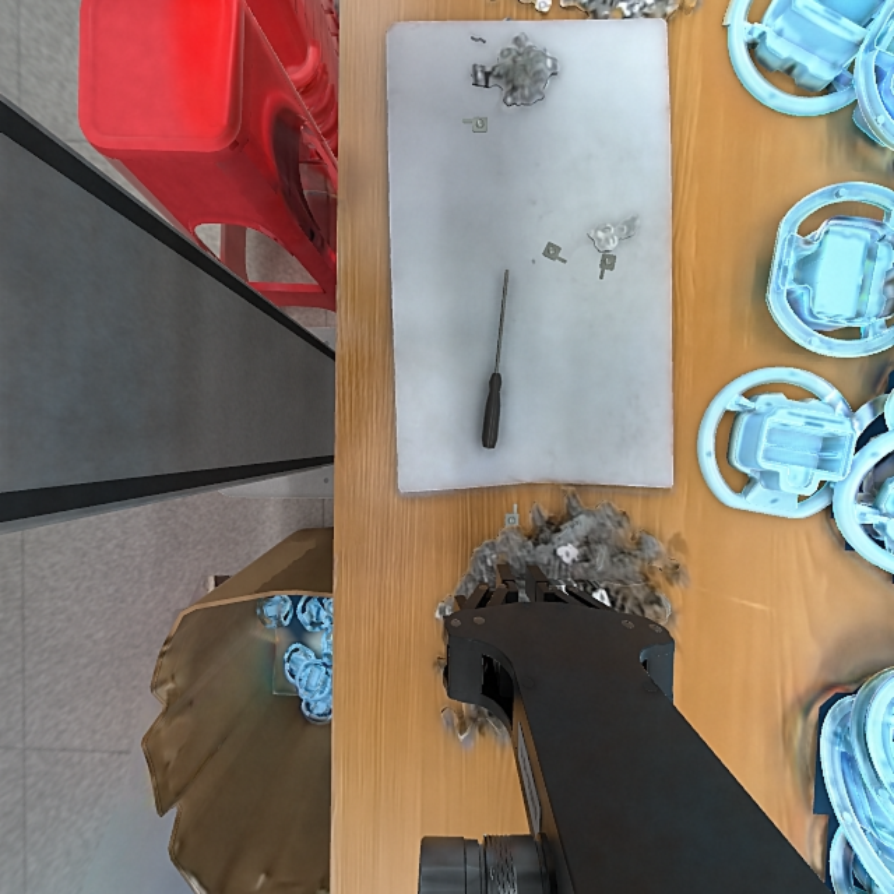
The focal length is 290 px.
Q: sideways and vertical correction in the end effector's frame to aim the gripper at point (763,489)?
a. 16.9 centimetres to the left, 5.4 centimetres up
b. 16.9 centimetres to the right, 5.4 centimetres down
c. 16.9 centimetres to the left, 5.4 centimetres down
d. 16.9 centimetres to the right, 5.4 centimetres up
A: d.
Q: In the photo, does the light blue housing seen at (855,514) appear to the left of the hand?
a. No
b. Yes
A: a.
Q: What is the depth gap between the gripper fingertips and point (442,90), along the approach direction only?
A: 1.5 centimetres
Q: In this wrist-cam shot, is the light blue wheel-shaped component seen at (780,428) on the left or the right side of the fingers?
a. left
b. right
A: b.
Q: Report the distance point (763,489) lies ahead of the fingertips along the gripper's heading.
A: 1.7 centimetres
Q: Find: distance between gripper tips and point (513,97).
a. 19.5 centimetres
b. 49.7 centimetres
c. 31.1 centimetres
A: c.
